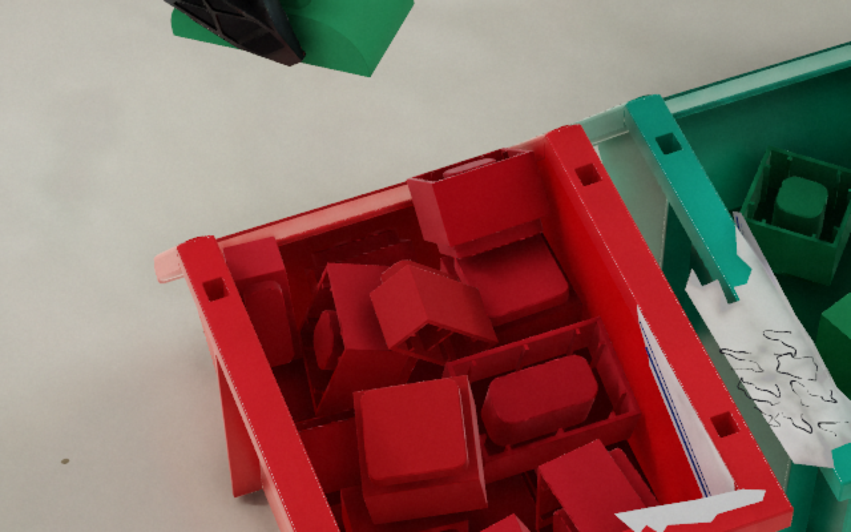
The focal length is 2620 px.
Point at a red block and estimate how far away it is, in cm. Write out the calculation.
Position in the image: (431, 438)
Opposite edges: (409, 383), (428, 515)
Apparent span = √((428 − 409)² + (515 − 383)²) = 133 px
True span ≈ 3.6 cm
Distance from the camera = focal length × true span ÷ apparent span = 2620 × 3.6 ÷ 133 = 70.9 cm
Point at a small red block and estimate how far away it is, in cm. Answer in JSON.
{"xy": [426, 310], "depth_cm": 70.8}
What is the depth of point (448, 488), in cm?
68.4
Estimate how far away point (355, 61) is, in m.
0.720
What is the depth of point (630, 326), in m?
0.705
